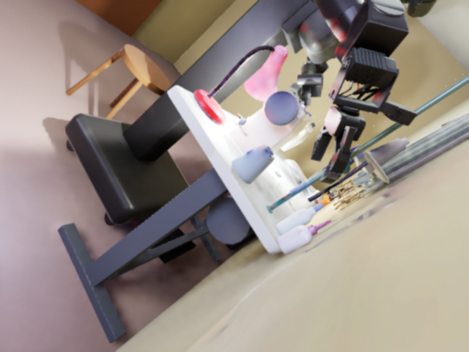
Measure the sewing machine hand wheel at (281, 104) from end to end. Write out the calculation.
Real size ~ 10.1 cm
Edge pixels: (281, 90), (281, 125)
Size in the image = 125 - 90 = 35 px
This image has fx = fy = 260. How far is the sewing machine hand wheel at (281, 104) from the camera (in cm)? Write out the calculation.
Distance from the camera = focal length * real size / size in the image = 260 * 10.1 / 35 = 75.0 cm
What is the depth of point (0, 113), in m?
1.108
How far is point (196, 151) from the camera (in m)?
2.583
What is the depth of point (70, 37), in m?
1.950
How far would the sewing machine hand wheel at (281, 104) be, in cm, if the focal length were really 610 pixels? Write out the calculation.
Distance from the camera = focal length * real size / size in the image = 610 * 10.1 / 35 = 176.0 cm
